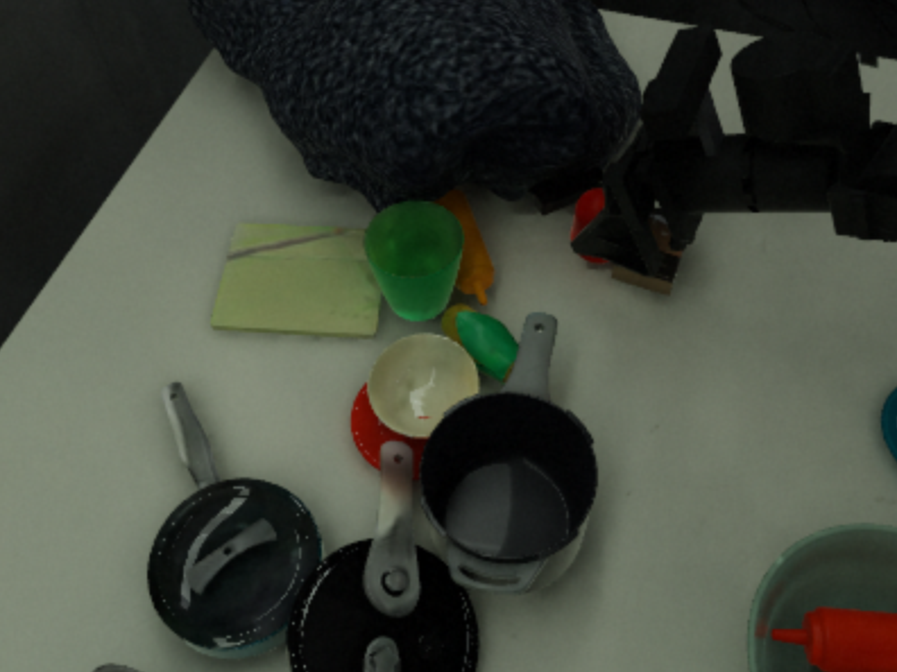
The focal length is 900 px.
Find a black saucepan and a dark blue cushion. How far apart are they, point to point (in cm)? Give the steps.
Black saucepan: at (526, 451), depth ≈ 65.9 cm
Dark blue cushion: at (542, 89), depth ≈ 67.1 cm
Gap across the image ≈ 26.8 cm
Depth gap = 67.1 - 65.9 = 1.2 cm
Distance = √(gap across the image² + depth gap²) = √(26.8² + 1.2²) = 26.8 cm
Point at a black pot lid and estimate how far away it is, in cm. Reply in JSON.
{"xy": [402, 639], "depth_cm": 56.0}
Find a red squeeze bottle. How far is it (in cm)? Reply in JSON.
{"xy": [855, 641], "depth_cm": 51.7}
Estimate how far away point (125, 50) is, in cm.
123.4
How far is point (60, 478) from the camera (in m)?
0.666
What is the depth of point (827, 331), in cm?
72.3
